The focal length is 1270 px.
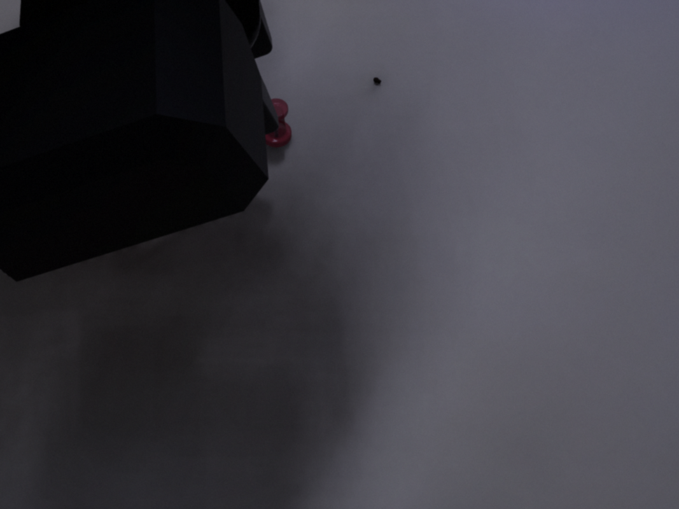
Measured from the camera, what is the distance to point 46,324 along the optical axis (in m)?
0.337

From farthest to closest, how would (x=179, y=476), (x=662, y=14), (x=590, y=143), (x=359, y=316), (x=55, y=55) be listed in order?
(x=662, y=14) > (x=590, y=143) > (x=359, y=316) > (x=179, y=476) > (x=55, y=55)

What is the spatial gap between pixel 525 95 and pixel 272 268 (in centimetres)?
9.9

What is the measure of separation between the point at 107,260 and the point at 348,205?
0.069 metres

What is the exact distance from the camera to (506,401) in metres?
0.329

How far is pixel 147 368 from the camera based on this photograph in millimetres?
330

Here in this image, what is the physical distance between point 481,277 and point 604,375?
4.3 cm

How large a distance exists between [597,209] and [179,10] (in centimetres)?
16.6

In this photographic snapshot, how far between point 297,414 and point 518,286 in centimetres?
7.2

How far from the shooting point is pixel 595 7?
40.6cm

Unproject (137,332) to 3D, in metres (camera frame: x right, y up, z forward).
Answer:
(-0.053, -0.021, 0.336)

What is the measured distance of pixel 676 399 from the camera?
1.088ft

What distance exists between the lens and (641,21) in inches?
15.89

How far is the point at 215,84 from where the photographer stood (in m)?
0.232

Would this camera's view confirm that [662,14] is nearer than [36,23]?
No

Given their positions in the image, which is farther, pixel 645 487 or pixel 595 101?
pixel 595 101

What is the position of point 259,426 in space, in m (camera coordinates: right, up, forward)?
(-0.020, -0.044, 0.323)

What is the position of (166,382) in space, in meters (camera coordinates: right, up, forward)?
(-0.045, -0.033, 0.328)

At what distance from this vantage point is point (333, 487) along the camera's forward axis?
31.5cm

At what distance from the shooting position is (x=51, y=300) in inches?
13.42

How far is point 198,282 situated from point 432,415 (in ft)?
0.240

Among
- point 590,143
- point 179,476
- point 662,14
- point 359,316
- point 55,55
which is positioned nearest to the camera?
point 55,55

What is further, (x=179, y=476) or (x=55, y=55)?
(x=179, y=476)
